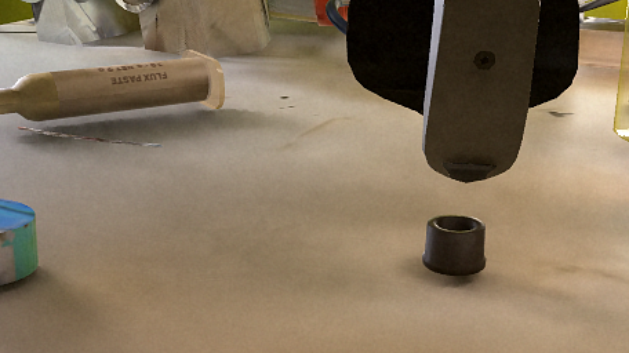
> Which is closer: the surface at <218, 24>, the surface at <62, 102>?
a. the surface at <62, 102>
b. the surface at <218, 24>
a.
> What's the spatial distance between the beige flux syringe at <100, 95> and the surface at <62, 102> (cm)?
1.5cm
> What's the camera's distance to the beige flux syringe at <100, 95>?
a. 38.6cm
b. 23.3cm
a.
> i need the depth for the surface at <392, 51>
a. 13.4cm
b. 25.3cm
b.
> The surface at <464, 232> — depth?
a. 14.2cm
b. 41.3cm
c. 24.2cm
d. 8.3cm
c.
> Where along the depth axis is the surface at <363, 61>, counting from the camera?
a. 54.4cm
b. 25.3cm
b.
